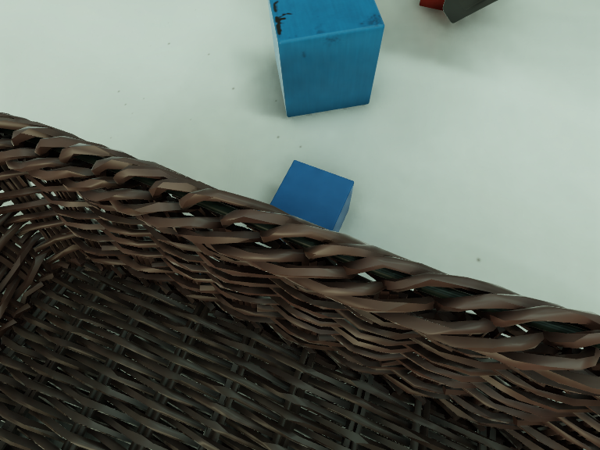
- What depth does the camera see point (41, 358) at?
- 0.137 metres
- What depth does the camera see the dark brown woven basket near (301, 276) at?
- 0.088 metres
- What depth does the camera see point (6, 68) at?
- 0.222 metres
